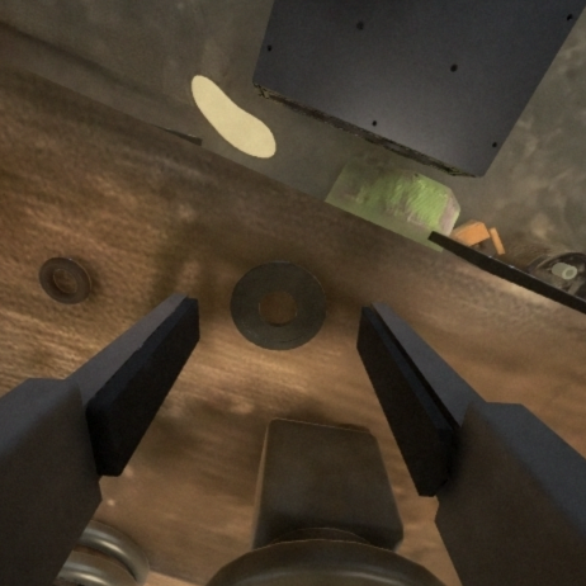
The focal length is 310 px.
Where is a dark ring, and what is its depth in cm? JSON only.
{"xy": [78, 294], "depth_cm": 9.0}
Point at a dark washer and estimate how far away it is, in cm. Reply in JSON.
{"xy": [278, 334], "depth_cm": 9.3}
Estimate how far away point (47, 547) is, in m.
0.036
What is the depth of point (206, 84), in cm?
89.1
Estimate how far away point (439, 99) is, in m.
0.592
